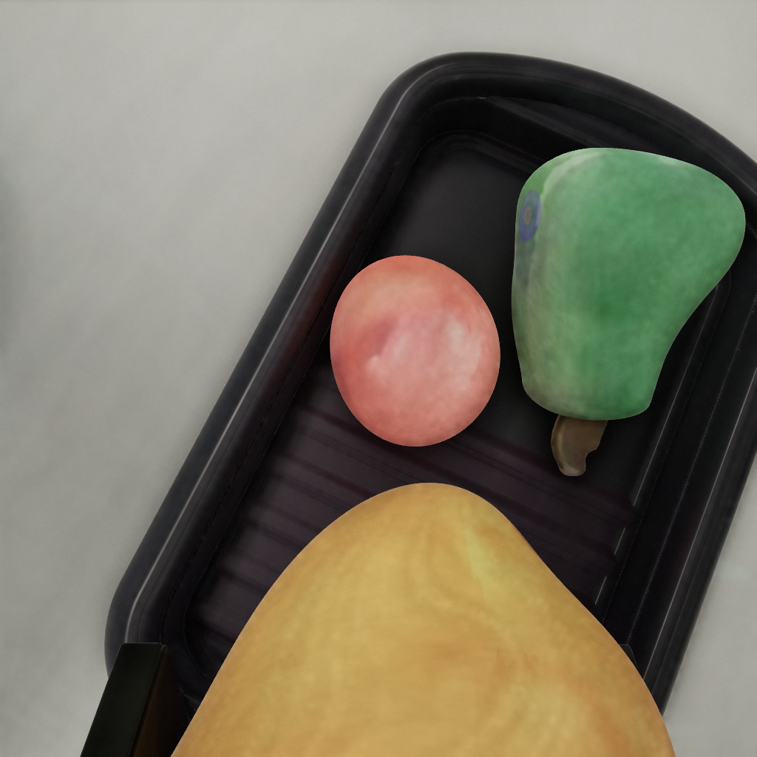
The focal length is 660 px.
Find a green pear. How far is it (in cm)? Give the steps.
Location: (613, 250)
Endpoints: (527, 395), (668, 156)
Apparent size = sqrt((668 - 527)^2 + (395 - 156)^2) = 277 px
Actual size: about 7.8 cm
Depth = focal length * actual size / apparent size = 660 * 7.8 / 277 = 18.6 cm
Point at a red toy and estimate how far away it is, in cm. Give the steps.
Location: (395, 307)
Endpoints: (415, 255), (415, 446)
Apparent size = 446 - 255 = 191 px
Actual size: about 5.6 cm
Depth = focal length * actual size / apparent size = 660 * 5.6 / 191 = 19.4 cm
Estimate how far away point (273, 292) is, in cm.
23.4
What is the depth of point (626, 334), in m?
0.187
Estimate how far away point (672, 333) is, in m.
0.193
